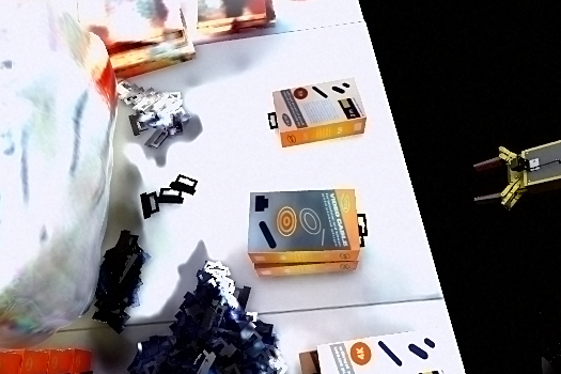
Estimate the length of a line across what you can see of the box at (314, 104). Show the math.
Real size ~ 10.9 cm
Endpoints: (311, 84), (321, 141)
Size in the image = sqrt((321 - 311)**2 + (141 - 84)**2) = 58 px
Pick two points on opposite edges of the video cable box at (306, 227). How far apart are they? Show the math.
Real size ~ 10.6 cm
Endpoints: (305, 190), (308, 261)
Size in the image = sqrt((308 - 305)**2 + (261 - 190)**2) = 71 px
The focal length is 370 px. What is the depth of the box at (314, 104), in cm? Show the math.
Distance from the camera = focal length * real size / size in the image = 370 * 10.9 / 58 = 69.5 cm
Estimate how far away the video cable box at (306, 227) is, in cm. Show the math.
Distance from the camera = focal length * real size / size in the image = 370 * 10.6 / 71 = 55.2 cm
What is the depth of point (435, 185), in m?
1.483
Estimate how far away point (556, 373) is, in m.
1.062
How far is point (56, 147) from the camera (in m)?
0.478
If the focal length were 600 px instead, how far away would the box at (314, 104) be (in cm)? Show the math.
Distance from the camera = focal length * real size / size in the image = 600 * 10.9 / 58 = 112.8 cm
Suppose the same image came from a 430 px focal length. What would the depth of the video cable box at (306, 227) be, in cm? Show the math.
Distance from the camera = focal length * real size / size in the image = 430 * 10.6 / 71 = 64.2 cm
